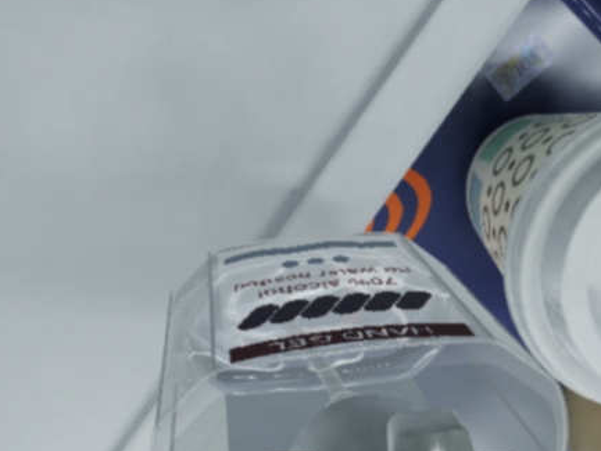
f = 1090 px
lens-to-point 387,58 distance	13.2 inches
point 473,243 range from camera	16.8 inches
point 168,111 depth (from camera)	13.1 inches
